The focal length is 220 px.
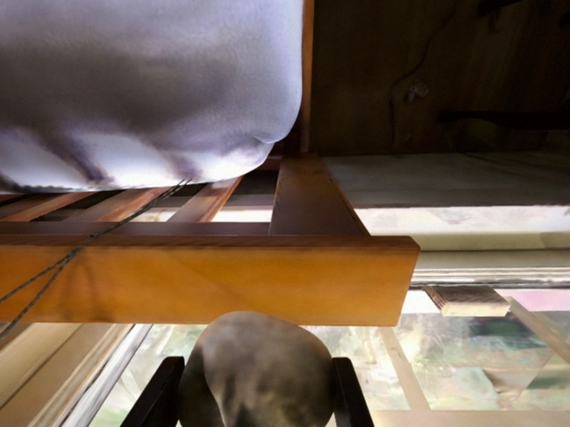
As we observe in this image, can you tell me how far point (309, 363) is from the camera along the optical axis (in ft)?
0.251

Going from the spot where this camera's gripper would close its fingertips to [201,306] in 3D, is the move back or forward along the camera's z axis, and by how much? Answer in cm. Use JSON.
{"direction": "forward", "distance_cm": 4.5}

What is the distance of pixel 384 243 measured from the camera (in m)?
0.119

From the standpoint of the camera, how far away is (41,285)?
0.436ft

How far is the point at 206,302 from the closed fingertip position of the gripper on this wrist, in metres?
0.058

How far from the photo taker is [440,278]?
13.26 inches

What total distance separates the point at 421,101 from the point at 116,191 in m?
1.130

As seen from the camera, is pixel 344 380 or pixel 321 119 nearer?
pixel 344 380

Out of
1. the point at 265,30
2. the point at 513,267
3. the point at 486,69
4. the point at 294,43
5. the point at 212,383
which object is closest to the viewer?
the point at 212,383

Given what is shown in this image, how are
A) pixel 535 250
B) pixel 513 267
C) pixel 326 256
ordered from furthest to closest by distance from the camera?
1. pixel 535 250
2. pixel 513 267
3. pixel 326 256

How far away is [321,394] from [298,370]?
1.1 cm

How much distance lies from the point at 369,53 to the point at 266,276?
0.993 metres

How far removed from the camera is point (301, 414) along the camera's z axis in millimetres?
70

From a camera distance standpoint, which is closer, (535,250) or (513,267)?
(513,267)

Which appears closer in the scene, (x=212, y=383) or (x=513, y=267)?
(x=212, y=383)

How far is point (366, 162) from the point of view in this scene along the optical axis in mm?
828

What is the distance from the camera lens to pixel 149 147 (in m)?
0.210

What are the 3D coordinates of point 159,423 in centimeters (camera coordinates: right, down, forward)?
(-4.0, 6.7, 6.8)

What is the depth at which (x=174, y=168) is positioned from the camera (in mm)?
224

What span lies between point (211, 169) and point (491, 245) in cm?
46.5

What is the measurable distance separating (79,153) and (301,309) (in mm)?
254

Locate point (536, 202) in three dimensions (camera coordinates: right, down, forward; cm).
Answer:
(40.4, -1.8, 34.6)

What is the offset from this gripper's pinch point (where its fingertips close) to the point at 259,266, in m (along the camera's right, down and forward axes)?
(-0.004, -0.036, 0.030)

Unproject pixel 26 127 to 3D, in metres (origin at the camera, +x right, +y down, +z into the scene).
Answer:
(-0.240, -0.080, 0.200)

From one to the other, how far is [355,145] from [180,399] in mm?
1012

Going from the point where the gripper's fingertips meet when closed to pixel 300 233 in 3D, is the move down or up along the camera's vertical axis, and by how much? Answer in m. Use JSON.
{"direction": "up", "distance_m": 0.052}

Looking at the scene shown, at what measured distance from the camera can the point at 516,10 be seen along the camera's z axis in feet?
2.463
